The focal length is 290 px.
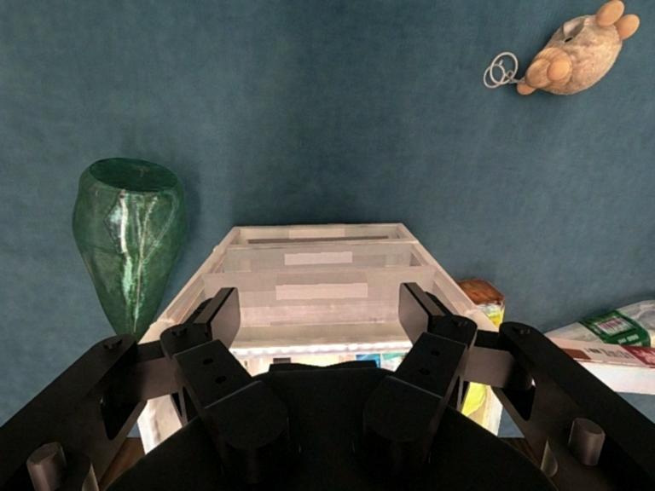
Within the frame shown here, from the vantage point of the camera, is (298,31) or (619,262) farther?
(619,262)

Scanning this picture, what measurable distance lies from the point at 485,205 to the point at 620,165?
0.545 ft

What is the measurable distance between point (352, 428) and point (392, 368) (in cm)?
16.2

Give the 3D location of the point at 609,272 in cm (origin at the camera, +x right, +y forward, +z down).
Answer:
(40.6, 41.6, 3.9)

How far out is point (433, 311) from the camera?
11.2 centimetres

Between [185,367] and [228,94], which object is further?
[228,94]

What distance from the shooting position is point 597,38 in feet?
0.805

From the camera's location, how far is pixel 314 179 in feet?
1.122

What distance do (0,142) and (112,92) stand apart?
13.9cm

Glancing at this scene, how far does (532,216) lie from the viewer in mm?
375

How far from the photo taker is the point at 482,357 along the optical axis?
3.81 inches

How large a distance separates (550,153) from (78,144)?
537mm

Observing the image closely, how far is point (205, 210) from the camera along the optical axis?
350 millimetres

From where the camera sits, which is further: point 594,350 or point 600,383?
point 594,350

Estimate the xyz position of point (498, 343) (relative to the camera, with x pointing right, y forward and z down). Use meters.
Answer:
(0.058, 0.098, 0.033)

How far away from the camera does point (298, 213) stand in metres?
0.358

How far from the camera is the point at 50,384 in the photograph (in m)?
0.074
